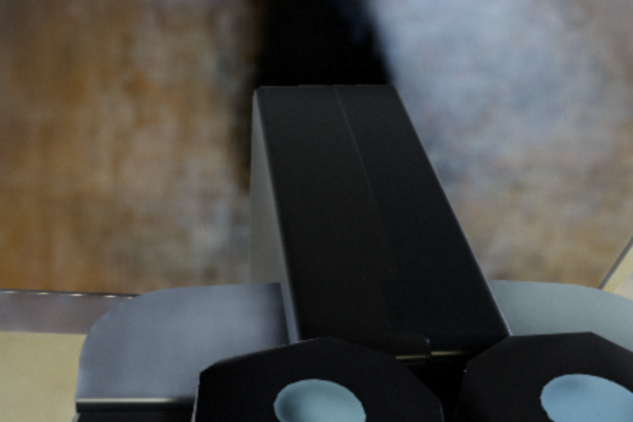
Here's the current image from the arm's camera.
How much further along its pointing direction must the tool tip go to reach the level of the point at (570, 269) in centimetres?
0.9 centimeters.
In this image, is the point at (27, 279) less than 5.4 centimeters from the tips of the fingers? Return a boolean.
True
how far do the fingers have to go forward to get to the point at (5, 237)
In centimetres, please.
0.5 centimeters.
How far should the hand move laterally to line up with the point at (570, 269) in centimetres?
Right: 2.9 centimeters.
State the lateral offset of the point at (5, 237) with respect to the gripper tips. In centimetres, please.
Left: 3.0 centimeters.
